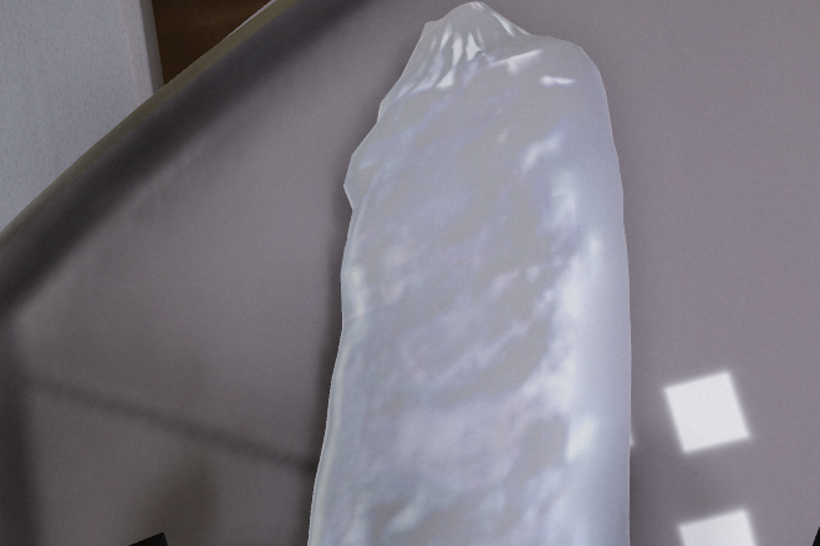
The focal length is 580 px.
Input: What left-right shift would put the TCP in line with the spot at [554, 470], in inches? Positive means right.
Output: 0.5
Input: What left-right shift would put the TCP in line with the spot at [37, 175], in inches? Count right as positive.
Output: -8.3
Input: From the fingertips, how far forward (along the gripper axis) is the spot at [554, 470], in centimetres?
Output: 0.7
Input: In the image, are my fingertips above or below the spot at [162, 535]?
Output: above
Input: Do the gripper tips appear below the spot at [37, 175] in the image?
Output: yes
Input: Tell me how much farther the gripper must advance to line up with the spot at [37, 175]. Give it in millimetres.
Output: 180
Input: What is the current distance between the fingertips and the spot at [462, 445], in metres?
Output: 0.013
